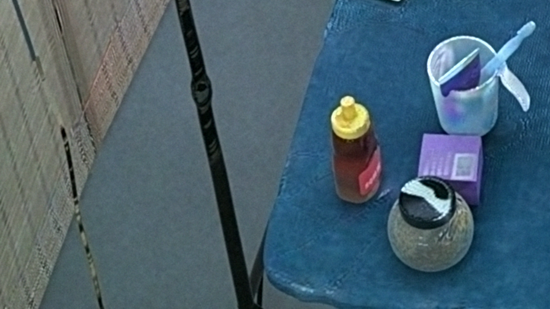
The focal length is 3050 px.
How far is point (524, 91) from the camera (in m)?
3.550
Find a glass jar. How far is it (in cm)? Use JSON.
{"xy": [411, 247], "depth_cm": 341.0}
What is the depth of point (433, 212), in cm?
339.7
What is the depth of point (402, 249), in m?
3.420
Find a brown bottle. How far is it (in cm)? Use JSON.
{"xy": [352, 177], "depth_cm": 347.6}
